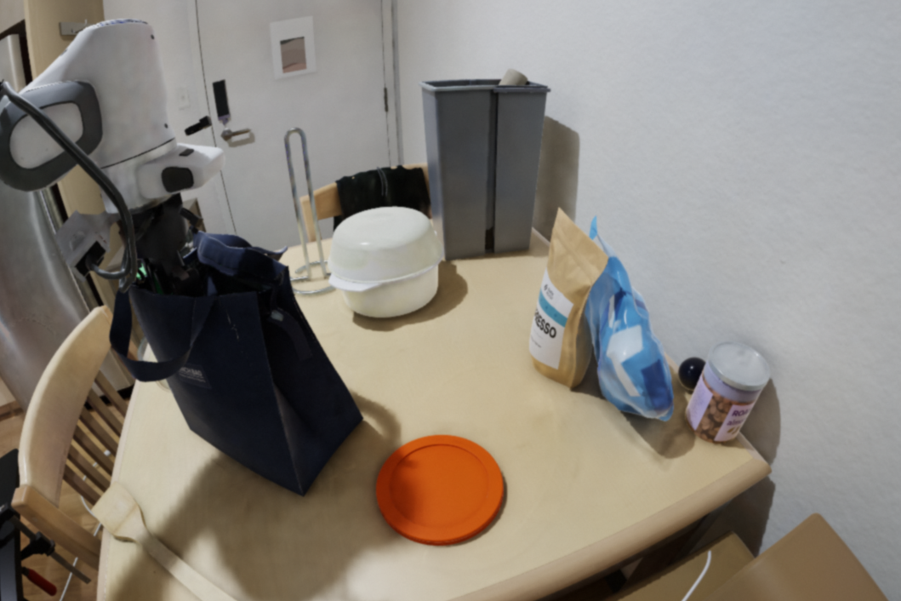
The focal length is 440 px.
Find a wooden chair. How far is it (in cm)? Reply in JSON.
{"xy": [56, 420], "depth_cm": 43.3}
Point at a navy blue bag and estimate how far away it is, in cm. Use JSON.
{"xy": [256, 344], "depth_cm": 36.7}
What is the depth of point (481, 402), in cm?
59.7
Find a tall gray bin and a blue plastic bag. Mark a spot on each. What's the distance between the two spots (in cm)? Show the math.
Tall gray bin: pixel (468, 114), depth ≈ 70.1 cm
Blue plastic bag: pixel (617, 323), depth ≈ 48.3 cm
Gap in the image plane ≈ 43.4 cm
Depth gap = 70.1 − 48.3 = 21.8 cm
Distance = √(gap in the image plane² + depth gap²) = √(43.4² + 21.8²) = 48.6 cm
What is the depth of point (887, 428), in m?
0.36
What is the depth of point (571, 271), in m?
0.53
